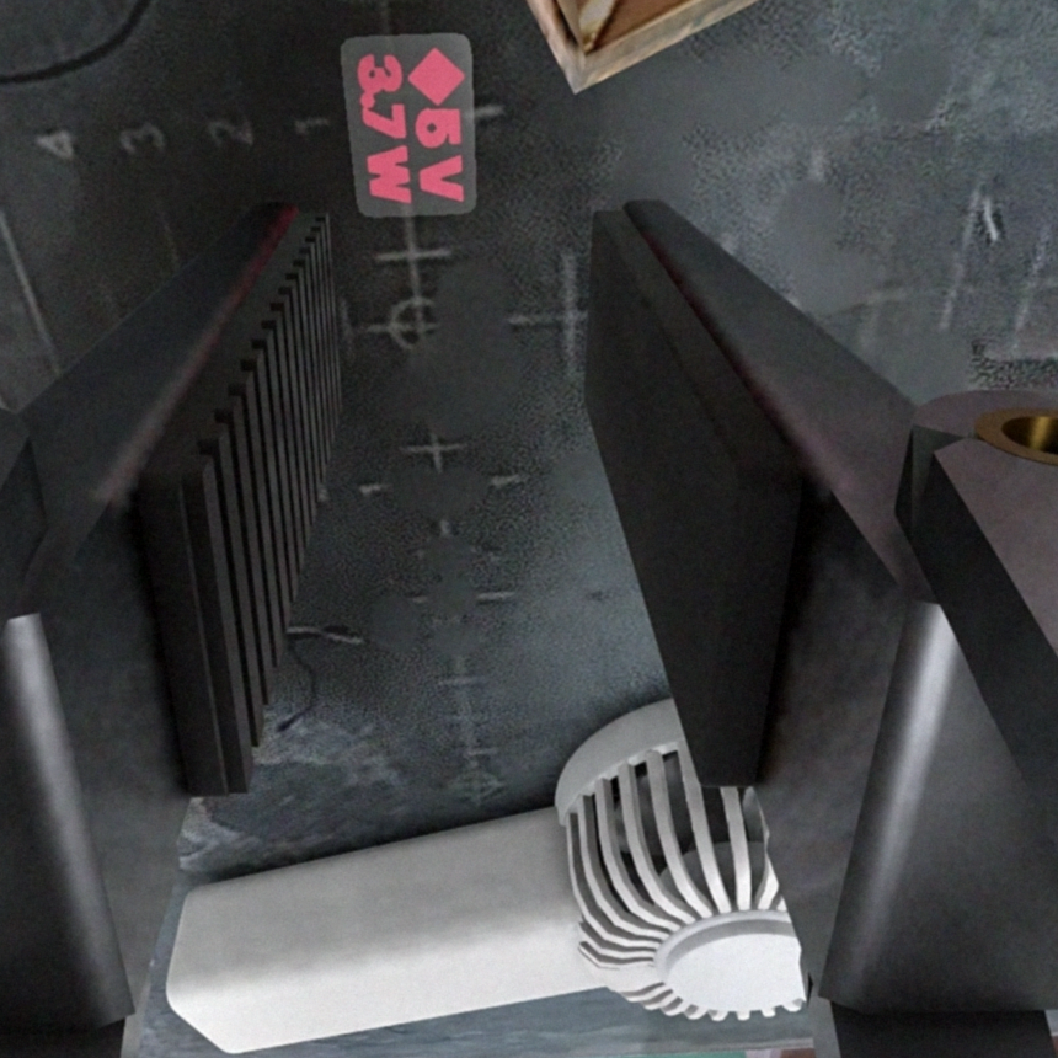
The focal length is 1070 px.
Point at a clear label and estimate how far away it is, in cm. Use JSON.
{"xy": [395, 106], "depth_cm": 12.2}
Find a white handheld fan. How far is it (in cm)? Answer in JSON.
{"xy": [245, 984], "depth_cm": 20.2}
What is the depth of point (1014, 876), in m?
0.05
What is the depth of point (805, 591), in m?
0.05
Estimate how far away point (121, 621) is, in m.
0.05
